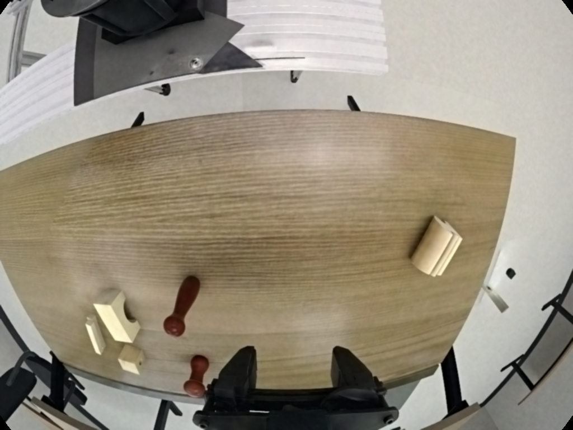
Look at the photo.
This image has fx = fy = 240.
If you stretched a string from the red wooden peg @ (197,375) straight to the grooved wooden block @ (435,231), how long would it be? 313 mm
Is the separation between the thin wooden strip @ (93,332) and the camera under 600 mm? yes
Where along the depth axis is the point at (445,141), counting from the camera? 192 mm
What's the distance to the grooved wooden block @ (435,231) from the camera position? 202 mm
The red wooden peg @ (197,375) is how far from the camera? 236 mm
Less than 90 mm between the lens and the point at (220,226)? no
